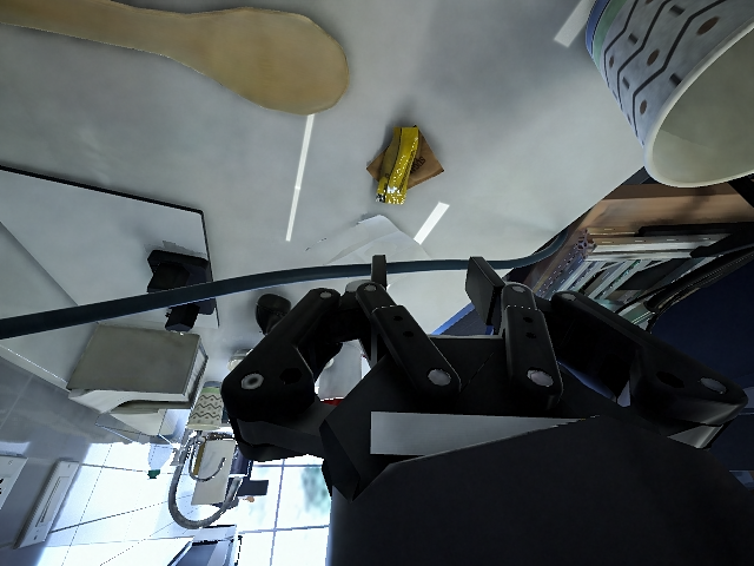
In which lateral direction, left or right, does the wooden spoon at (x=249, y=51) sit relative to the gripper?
left
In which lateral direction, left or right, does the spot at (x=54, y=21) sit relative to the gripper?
left
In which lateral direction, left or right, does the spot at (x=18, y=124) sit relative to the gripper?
left
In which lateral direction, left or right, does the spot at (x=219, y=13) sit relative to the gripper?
left
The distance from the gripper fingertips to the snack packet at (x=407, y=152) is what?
11.8 centimeters
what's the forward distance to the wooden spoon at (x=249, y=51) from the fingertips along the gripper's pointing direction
8.7 centimeters
